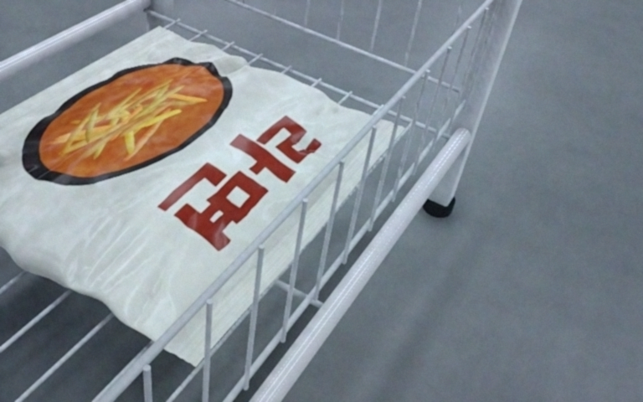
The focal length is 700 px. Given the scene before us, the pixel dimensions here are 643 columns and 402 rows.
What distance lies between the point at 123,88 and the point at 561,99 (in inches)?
16.23

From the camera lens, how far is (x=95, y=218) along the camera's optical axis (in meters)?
0.30

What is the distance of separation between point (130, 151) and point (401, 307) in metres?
0.19

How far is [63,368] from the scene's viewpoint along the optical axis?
36.3cm

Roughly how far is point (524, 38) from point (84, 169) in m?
0.53

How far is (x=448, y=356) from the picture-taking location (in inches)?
15.77

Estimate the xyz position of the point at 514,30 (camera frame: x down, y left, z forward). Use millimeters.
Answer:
(-176, -199, 725)

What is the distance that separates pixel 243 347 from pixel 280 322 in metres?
0.03

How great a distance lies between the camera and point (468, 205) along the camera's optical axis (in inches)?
19.84

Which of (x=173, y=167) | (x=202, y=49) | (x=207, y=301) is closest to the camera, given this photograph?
(x=207, y=301)

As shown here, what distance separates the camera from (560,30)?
74.0 cm

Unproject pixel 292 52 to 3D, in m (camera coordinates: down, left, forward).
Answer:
(-0.134, 0.026, 0.634)

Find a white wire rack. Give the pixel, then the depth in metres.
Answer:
(442, 179), 0.472 metres

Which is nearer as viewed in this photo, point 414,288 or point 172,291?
point 172,291

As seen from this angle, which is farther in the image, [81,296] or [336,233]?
[336,233]

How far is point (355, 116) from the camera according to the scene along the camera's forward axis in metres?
0.40

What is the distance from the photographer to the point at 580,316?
17.19 inches

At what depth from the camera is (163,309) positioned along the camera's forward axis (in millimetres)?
283
